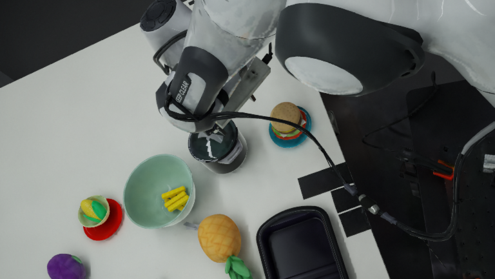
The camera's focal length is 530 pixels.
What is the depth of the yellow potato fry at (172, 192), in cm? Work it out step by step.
Real size ≈ 5.5 cm
Edges: (161, 197), (184, 188)
Size in the image = √((184 − 161)² + (197 − 188)²) = 25 px
Distance from the camera = focal length × real size ÷ size in the image = 530 × 5.5 ÷ 25 = 116.6 cm
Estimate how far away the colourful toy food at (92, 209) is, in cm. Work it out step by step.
Real size ≈ 4.8 cm
Edges: (87, 219), (97, 200)
Size in the image = √((97 − 87)² + (219 − 200)²) = 21 px
Distance from the camera = focal length × real size ÷ size in the image = 530 × 4.8 ÷ 21 = 121.1 cm
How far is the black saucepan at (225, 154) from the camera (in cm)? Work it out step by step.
Real size ≈ 10.6 cm
Edges: (213, 172), (241, 134)
Size in the image = √((241 − 213)² + (172 − 134)²) = 47 px
Distance from the camera = focal length × real size ÷ size in the image = 530 × 10.6 ÷ 47 = 119.5 cm
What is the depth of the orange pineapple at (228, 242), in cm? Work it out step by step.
Real size ≈ 7.9 cm
Edges: (209, 258), (240, 234)
Size in the image = √((240 − 209)² + (258 − 234)²) = 39 px
Distance from the camera = focal length × real size ÷ size in the image = 530 × 7.9 ÷ 39 = 107.4 cm
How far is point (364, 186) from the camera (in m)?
1.881
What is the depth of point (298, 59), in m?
0.420
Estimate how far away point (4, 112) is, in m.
1.517
